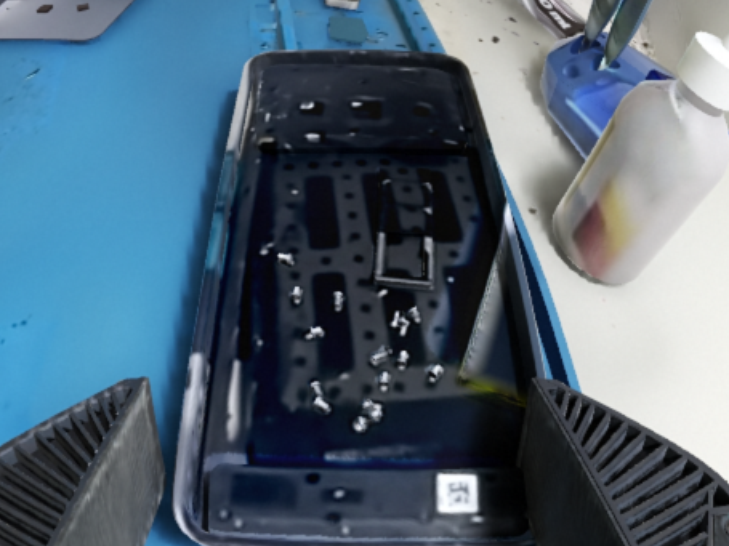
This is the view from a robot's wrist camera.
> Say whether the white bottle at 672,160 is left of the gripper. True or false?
False
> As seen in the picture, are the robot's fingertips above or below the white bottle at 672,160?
In the picture, the robot's fingertips are below the white bottle at 672,160.
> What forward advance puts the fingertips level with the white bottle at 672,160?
In the pointing direction, the distance still to close between the jaws and the white bottle at 672,160 is 0.03m.
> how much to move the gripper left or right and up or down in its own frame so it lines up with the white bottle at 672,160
To center the white bottle at 672,160 on the tool axis, the gripper moves 0.08m right and 0.05m up.
